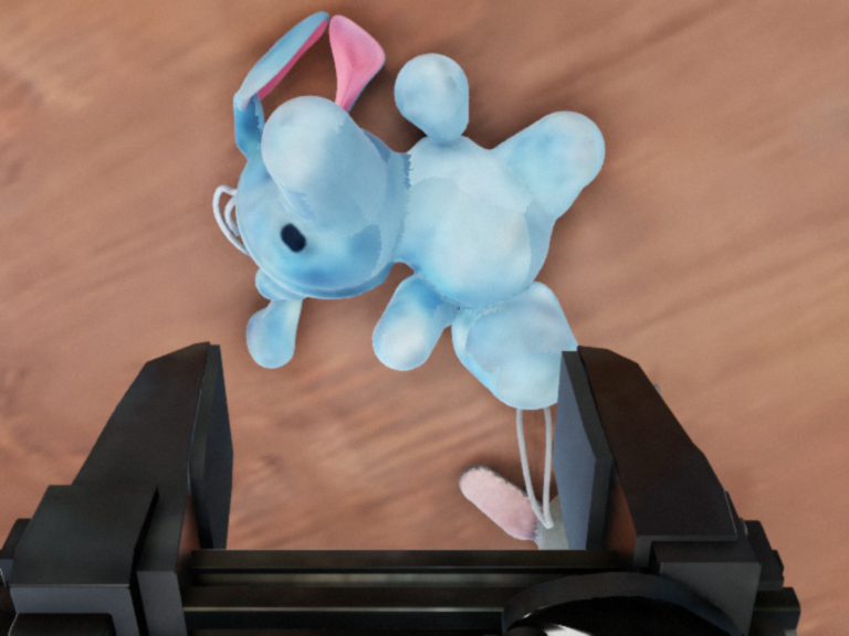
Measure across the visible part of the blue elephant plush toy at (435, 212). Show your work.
Actual span ≈ 6.1 cm
Opposite edges: (238, 180), (551, 231)
Span in pixels = √((551 − 238)² + (231 − 180)²) = 317 px
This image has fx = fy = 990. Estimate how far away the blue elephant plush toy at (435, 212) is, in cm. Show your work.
Depth = focal length × actual span ÷ span in pixels = 990 × 6.1 ÷ 317 = 19.1 cm
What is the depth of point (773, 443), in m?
0.248
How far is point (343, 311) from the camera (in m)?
0.232
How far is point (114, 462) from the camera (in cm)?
13.0
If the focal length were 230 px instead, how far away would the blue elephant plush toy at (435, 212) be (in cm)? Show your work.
Depth = focal length × actual span ÷ span in pixels = 230 × 6.1 ÷ 317 = 4.4 cm
